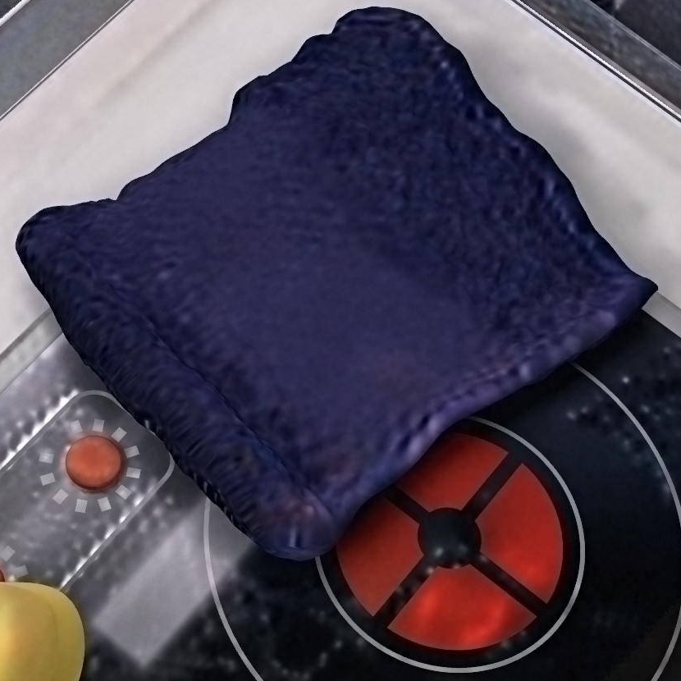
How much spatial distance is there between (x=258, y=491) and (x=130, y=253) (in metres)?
0.06

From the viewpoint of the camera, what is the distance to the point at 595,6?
0.46m

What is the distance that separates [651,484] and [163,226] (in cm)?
12.4

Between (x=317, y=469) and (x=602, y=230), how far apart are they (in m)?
0.11

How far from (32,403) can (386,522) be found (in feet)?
0.27

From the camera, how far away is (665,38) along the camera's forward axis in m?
0.66

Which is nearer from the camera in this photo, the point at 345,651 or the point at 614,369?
the point at 345,651

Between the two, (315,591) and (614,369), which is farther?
(614,369)

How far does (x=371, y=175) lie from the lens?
41.9 cm

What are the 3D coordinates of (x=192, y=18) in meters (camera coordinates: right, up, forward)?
(-0.037, 0.081, 0.459)

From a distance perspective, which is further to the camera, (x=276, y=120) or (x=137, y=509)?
(x=276, y=120)

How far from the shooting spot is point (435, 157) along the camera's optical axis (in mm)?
429

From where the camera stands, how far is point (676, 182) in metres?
0.45

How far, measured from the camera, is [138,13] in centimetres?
45.7

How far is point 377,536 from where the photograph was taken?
0.40 metres

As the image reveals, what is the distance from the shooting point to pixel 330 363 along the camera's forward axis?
39.6 centimetres

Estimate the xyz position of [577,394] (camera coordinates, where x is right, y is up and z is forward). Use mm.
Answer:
(55, -12, 420)
